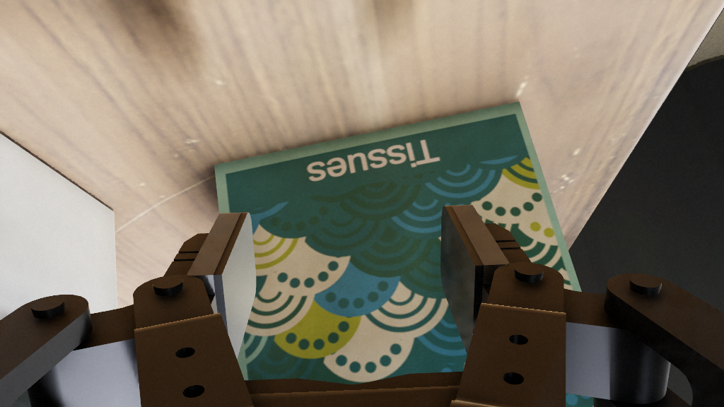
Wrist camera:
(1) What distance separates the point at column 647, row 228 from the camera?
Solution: Somewhere near 1844 mm.
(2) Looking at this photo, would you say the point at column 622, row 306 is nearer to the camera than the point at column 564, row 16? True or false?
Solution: true
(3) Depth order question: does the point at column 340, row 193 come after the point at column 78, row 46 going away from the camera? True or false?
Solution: true
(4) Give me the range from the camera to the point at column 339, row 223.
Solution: Roughly 216 mm from the viewpoint.
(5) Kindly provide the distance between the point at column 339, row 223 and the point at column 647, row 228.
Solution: ~1825 mm
